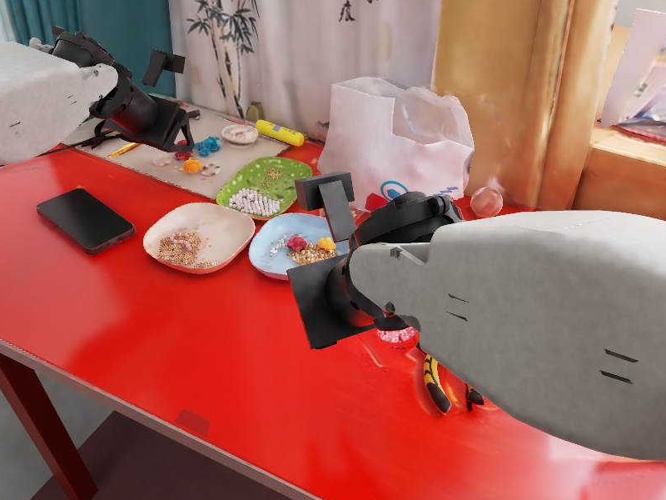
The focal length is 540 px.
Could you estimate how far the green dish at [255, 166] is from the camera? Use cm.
93.7
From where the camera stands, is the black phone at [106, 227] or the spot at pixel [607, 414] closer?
spot at pixel [607, 414]
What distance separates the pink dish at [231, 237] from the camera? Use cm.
79.2
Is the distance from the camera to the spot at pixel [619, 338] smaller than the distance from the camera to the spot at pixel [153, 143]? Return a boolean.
true
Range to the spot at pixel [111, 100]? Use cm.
72.9
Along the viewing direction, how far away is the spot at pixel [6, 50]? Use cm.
60.8
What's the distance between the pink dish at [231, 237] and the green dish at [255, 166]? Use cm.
19.3
